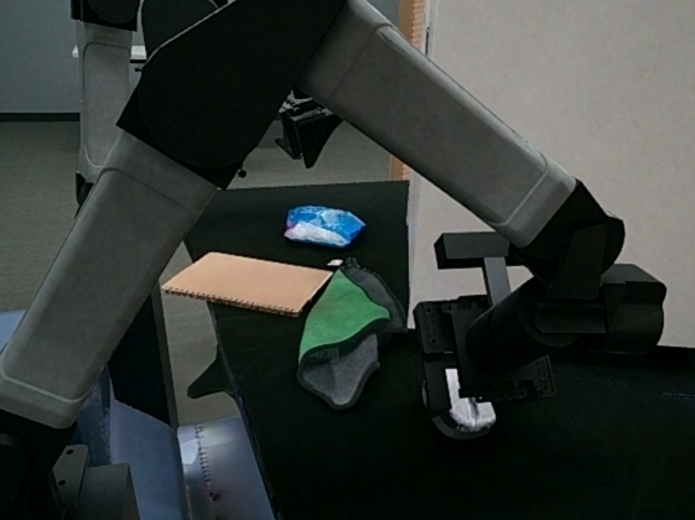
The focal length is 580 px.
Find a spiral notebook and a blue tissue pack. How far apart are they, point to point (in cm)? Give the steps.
Spiral notebook: pixel (223, 270), depth: about 88.2 cm
Blue tissue pack: pixel (316, 229), depth: about 100.8 cm
Gap across the image: about 15.2 cm
Depth gap = 100.8 - 88.2 = 12.6 cm
Distance = sqrt(gap across the image^2 + depth gap^2) = sqrt(15.2^2 + 12.6^2) = 19.7 cm
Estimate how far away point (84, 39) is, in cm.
70.9
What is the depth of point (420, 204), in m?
0.62
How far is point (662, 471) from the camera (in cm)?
55.8
